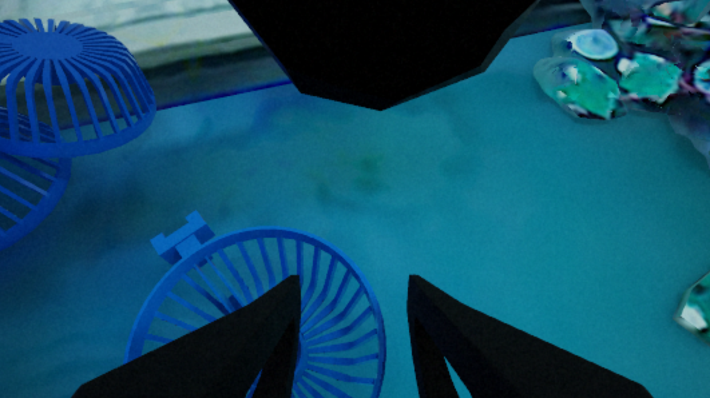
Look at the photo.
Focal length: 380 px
- Is the spot at 234,385 farther from the camera than the spot at 30,78? (yes/no)
= no
- The blue fan grille located at 178,249 is how far from the camera in mm?
= 143
- The spot at 215,353 is how far from the blue fan grille located at 178,249 in mm?
= 91
- Check if the spot at 428,327 is closer to camera than the spot at 151,8. (yes/no)
= yes
- What distance separates the spot at 30,78 from the spot at 234,385 in mm?
= 172
- Does the spot at 47,60 appear deeper in the image than the spot at 215,353? (yes/no)
= yes
- Camera distance of the spot at 667,15 in mm?
= 227
